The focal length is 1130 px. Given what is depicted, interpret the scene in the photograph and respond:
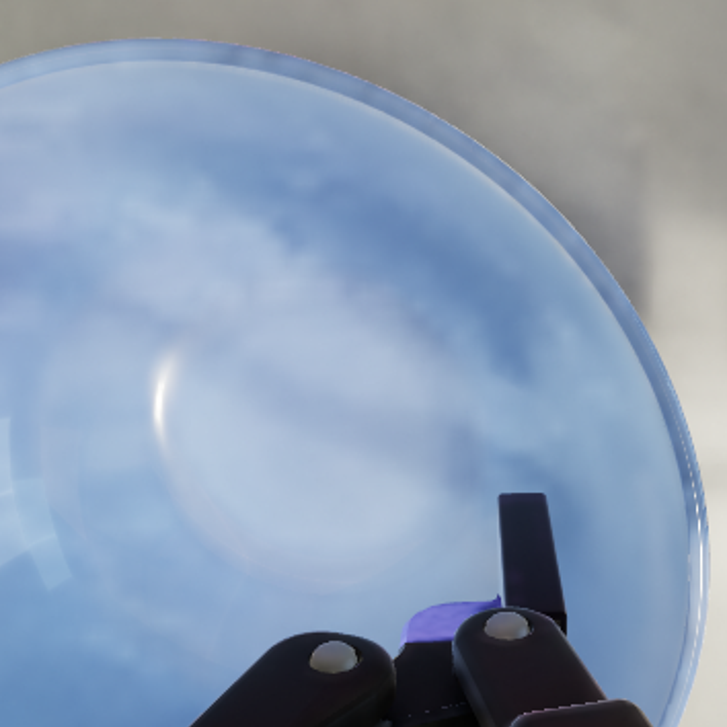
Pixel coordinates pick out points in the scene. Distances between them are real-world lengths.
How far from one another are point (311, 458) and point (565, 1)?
0.336ft

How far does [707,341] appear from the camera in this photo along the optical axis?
0.22m

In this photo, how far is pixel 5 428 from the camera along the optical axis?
228 mm

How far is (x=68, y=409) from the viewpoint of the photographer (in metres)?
0.23

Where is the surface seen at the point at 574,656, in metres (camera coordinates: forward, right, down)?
(0.112, 0.021, 0.030)

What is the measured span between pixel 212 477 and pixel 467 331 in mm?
65

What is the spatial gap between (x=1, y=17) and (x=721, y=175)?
0.468ft

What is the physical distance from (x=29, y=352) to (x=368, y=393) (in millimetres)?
66

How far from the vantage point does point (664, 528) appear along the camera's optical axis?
172 mm

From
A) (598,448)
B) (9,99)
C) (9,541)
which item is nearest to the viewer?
(9,99)

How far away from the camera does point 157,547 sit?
0.795ft

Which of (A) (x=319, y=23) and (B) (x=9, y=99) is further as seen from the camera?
(A) (x=319, y=23)

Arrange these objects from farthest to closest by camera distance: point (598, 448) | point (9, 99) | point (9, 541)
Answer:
1. point (9, 541)
2. point (598, 448)
3. point (9, 99)

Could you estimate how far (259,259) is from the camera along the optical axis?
0.23 m

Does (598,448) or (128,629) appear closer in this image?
(598,448)

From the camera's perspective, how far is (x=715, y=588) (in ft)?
0.75

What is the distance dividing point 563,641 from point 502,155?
0.12m

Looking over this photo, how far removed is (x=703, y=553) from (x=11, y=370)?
5.45 inches

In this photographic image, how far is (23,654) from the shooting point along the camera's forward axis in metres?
0.23

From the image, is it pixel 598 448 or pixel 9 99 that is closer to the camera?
pixel 9 99

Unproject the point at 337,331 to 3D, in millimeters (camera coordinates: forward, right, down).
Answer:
(228, -5, -6)

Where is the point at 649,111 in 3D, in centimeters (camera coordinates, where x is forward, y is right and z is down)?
(20.9, 5.3, -4.7)

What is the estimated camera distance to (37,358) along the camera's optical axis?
22.8 cm
